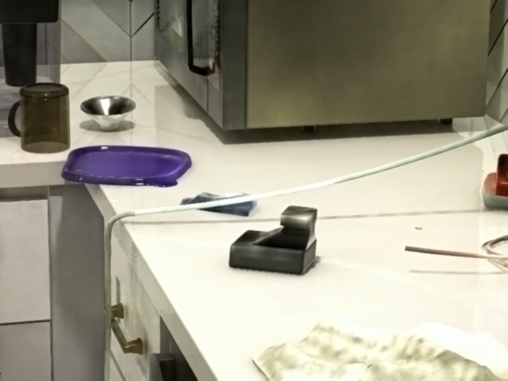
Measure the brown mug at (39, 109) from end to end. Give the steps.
Actual size ≈ 10.7 cm
Endpoints: (39, 82), (39, 153)
Apparent size = 153 - 82 = 71 px
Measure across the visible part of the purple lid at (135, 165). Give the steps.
Actual size ≈ 17.2 cm
Endpoints: (64, 163), (189, 167)
Apparent size = sqrt((189 - 64)^2 + (167 - 163)^2) = 125 px
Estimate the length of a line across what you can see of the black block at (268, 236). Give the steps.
Actual size ≈ 8.8 cm
Endpoints: (242, 234), (316, 242)
Apparent size = sqrt((316 - 242)^2 + (242 - 234)^2) = 74 px
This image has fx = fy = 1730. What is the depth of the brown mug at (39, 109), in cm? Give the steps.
Depth = focal length * actual size / apparent size = 1730 * 10.7 / 71 = 260.7 cm
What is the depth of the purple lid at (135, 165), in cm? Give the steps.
Depth = focal length * actual size / apparent size = 1730 * 17.2 / 125 = 238.0 cm
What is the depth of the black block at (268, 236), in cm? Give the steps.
Depth = focal length * actual size / apparent size = 1730 * 8.8 / 74 = 205.7 cm
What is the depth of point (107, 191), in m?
2.28
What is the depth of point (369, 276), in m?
1.96
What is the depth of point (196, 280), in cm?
194.5
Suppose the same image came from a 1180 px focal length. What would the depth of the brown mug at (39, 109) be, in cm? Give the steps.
Depth = focal length * actual size / apparent size = 1180 * 10.7 / 71 = 177.8 cm
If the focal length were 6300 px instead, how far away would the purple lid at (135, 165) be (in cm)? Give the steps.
Depth = focal length * actual size / apparent size = 6300 * 17.2 / 125 = 866.9 cm
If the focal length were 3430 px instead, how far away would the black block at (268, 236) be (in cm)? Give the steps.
Depth = focal length * actual size / apparent size = 3430 * 8.8 / 74 = 407.9 cm
